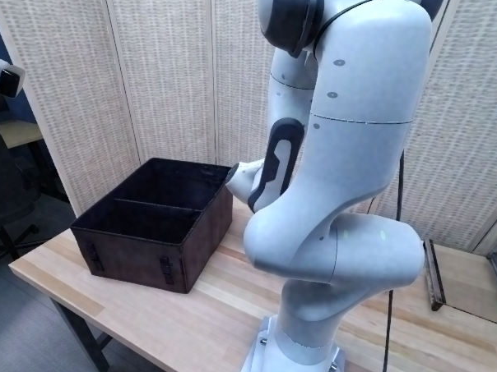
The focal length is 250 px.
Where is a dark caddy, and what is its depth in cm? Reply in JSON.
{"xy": [184, 213], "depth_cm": 78.0}
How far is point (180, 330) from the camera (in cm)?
63.9
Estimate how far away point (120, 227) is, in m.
0.870
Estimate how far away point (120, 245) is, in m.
0.677
